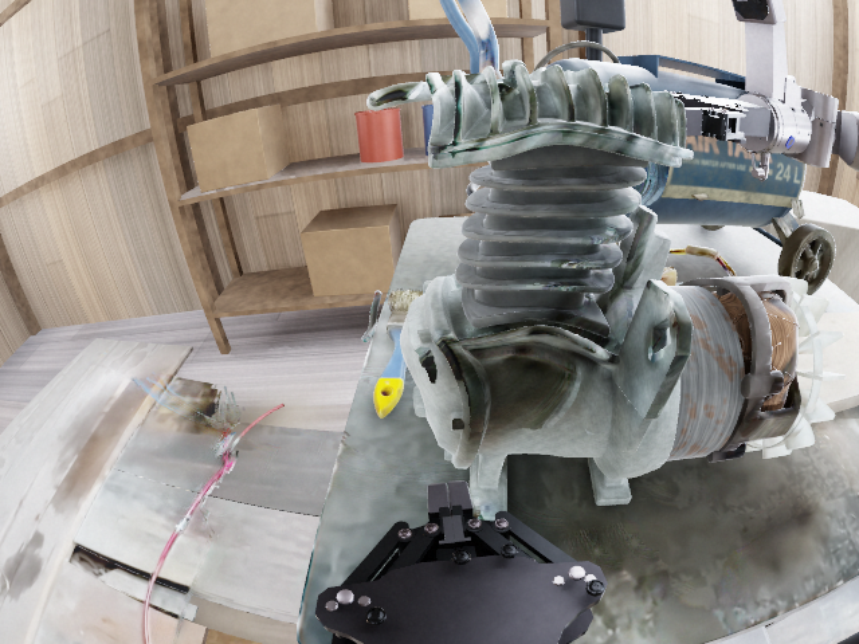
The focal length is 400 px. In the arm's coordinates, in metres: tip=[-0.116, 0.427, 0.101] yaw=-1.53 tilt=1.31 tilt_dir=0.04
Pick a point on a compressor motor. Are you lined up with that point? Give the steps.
Compressor motor: pixel (565, 366)
Where the gripper would land, going straight down: (451, 561)
Offset right in the picture ~ 0.065 m
Offset up in the picture ~ 0.039 m
Picture right, in the arm's axes = (cos(yaw), sin(yaw)) = (cos(-1.53), sin(-1.53)) = (0.041, -0.999)
Picture up, in the arm's axes = (-sin(yaw), cos(yaw)) = (0.999, 0.041)
Move = offset right * picture right + offset up * picture up = 0.065 * (0.041, -0.999) + 0.039 * (0.999, 0.041) = (0.042, -0.063) m
Target = tip + move = (-0.116, 0.427) + (0.042, -0.063) = (-0.074, 0.364) m
Length of the move = sqrt(0.042**2 + (-0.063)**2) = 0.076 m
Lined up (within 0.02 m)? 0.076 >= 0.02, so no
